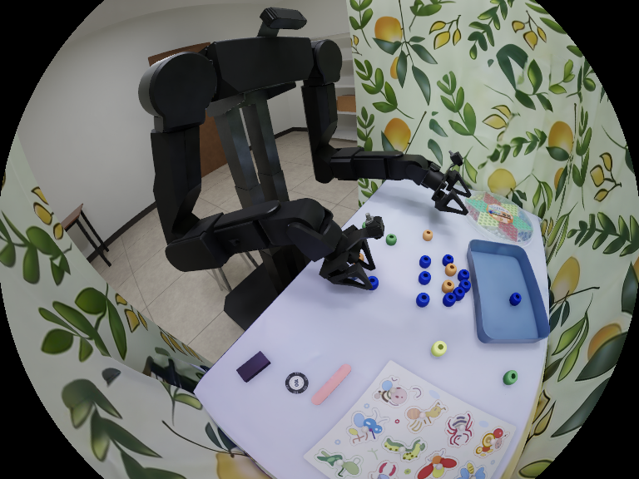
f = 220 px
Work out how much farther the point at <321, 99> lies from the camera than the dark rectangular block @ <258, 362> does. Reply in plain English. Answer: Just about 19 centimeters.
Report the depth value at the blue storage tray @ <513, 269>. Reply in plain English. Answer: 41 centimeters or so.
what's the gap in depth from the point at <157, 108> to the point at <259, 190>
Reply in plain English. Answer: Close to 39 centimeters.
